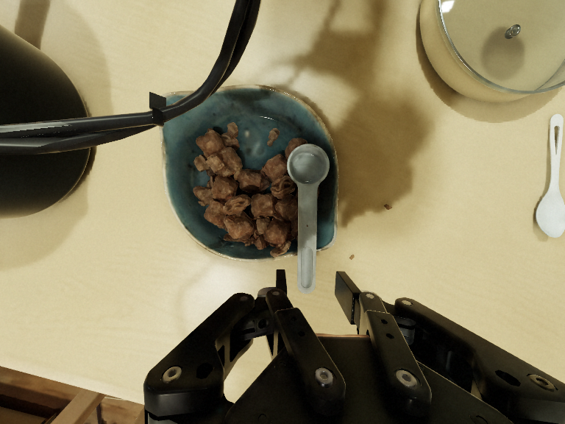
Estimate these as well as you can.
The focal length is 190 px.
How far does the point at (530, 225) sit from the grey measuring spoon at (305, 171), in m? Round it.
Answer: Around 0.31m.
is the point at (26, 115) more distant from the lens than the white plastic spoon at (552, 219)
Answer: No.
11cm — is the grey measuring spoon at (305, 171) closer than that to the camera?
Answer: No.
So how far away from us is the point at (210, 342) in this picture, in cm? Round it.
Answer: Around 7cm.
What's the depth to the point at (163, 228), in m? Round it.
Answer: Around 0.23m.
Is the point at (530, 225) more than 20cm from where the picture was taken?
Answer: Yes.
